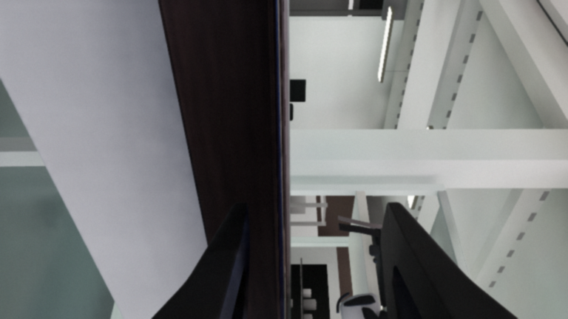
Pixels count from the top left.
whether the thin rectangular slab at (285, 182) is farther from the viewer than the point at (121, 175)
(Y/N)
N
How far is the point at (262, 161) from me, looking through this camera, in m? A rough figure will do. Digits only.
0.13
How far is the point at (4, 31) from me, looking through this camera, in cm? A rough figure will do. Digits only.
14
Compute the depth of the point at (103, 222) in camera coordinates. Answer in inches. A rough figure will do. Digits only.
8
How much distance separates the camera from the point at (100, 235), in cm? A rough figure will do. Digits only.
21
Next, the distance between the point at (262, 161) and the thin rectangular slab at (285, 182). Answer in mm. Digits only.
41
